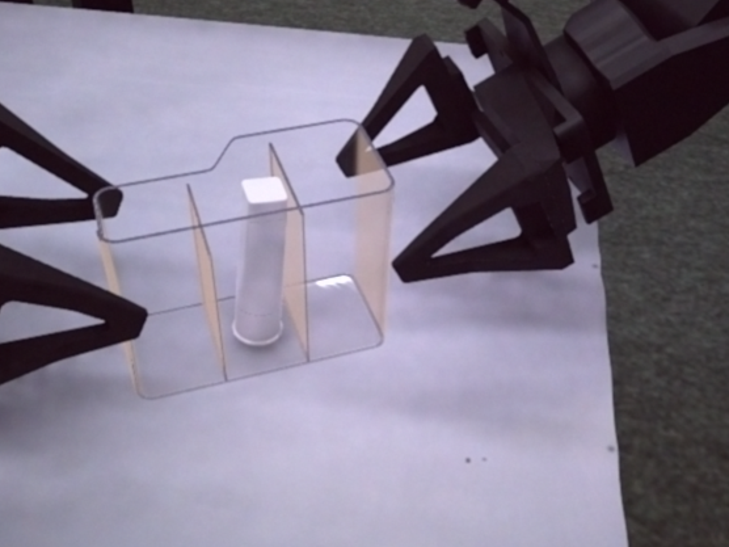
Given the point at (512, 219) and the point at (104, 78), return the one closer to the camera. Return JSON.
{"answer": "point at (512, 219)"}
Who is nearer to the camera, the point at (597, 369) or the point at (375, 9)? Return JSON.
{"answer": "point at (597, 369)"}
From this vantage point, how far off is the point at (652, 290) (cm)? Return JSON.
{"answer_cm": 139.6}
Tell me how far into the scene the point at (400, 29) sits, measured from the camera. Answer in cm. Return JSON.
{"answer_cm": 202.6}
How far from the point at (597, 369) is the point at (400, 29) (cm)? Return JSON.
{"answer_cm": 169.5}
